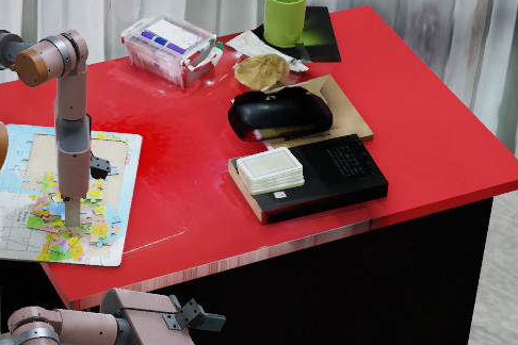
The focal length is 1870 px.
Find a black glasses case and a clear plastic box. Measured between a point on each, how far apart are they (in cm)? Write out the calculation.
Black glasses case: at (276, 114), depth ~ 298.2 cm
Clear plastic box: at (177, 66), depth ~ 308.8 cm
Difference in the image plane ~ 17.6 cm
Depth difference = 308.8 - 298.2 = 10.6 cm
Distance = sqrt(difference in the image plane**2 + depth difference**2) = sqrt(17.6**2 + 10.6**2) = 20.5 cm
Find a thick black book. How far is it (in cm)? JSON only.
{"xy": [336, 176], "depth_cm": 289.9}
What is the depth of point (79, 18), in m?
3.19
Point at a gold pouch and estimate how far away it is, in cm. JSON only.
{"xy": [257, 67], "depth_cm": 312.2}
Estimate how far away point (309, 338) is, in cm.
299.5
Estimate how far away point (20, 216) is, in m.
2.83
